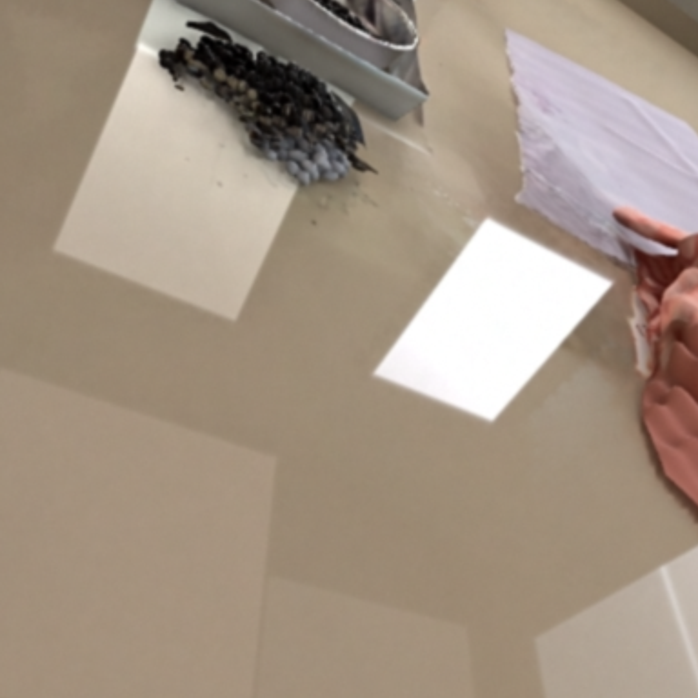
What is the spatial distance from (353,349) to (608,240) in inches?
21.60

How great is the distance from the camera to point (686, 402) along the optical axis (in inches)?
27.72

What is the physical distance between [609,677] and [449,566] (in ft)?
0.41

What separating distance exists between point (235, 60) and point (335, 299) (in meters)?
0.28

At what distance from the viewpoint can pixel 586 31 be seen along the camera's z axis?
1.93m

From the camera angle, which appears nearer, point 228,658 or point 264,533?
point 228,658

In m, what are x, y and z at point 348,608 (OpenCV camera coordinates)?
(0.000, 0.139, 0.408)

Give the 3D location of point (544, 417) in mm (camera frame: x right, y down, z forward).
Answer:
(165, 57, 624)

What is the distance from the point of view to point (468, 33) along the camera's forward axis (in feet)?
4.27

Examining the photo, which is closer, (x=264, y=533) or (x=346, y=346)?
(x=264, y=533)

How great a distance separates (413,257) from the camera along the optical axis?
2.260ft

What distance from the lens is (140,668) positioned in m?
0.34

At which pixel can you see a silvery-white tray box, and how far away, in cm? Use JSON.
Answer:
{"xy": [251, 19], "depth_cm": 79.5}

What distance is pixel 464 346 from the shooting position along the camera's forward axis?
0.63 m

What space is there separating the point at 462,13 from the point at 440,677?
1267 millimetres

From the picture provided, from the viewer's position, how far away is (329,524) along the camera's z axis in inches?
17.29

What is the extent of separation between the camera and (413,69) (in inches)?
35.95

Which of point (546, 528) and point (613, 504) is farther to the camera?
point (613, 504)
